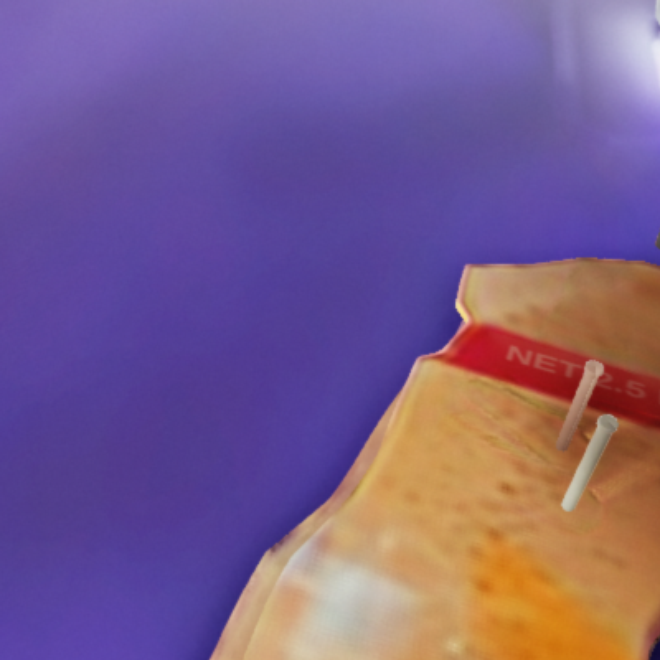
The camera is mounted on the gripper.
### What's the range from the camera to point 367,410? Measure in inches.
About 9.8 in

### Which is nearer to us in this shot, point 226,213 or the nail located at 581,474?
The nail located at 581,474

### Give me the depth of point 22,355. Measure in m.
About 0.268 m

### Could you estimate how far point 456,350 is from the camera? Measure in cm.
About 24.3 cm

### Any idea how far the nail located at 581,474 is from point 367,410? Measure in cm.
About 8.1 cm

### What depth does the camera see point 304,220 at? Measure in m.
About 0.320 m

